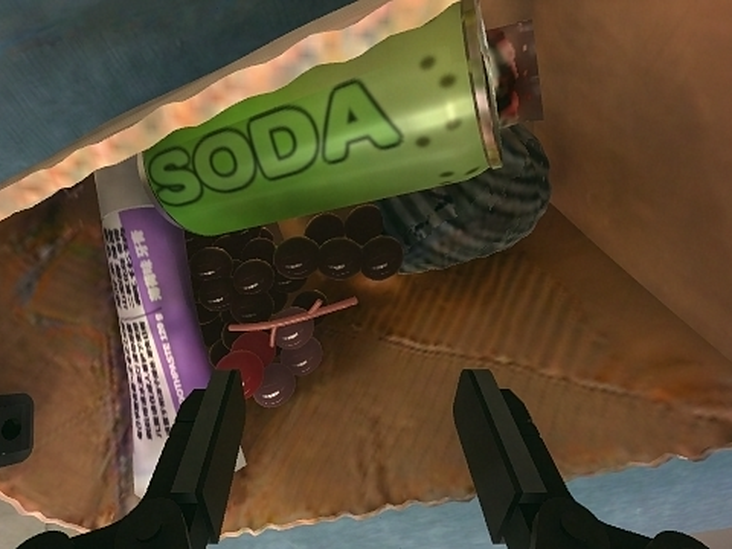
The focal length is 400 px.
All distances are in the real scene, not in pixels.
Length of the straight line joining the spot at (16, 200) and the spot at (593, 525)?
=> ~12.1 cm.
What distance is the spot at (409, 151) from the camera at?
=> ~11.5 cm.
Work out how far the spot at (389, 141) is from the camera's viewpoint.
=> ~11.4 cm.
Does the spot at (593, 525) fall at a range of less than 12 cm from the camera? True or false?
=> True.
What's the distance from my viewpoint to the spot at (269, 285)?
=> ~18.6 cm.
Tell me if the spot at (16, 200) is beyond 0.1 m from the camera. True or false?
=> False.
